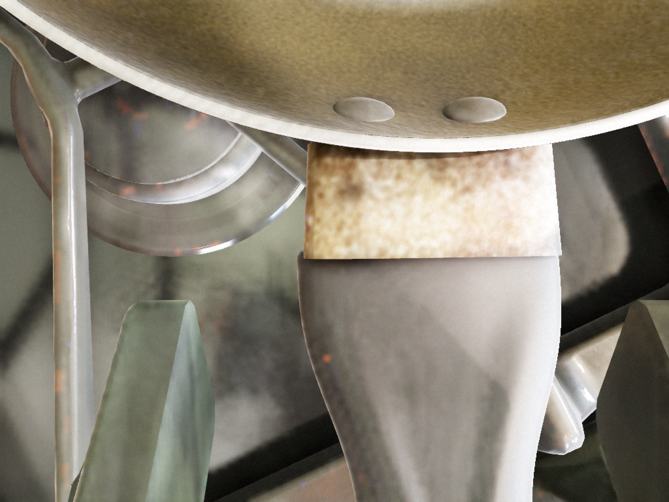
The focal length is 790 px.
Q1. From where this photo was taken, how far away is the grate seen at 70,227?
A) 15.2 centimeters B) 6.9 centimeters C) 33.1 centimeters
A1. A

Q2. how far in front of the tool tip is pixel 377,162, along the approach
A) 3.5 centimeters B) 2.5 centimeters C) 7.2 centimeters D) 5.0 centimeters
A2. A

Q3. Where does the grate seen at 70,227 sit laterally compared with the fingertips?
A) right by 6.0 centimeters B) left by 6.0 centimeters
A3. B

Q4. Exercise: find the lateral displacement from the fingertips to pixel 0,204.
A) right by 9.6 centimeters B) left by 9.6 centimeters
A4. B

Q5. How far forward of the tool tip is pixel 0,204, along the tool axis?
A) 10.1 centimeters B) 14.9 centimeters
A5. A

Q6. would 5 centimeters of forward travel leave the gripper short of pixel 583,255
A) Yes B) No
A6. A

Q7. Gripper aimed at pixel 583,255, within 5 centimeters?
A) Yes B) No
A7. B

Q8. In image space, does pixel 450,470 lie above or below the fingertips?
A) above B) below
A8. B

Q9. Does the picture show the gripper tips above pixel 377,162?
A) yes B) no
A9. B

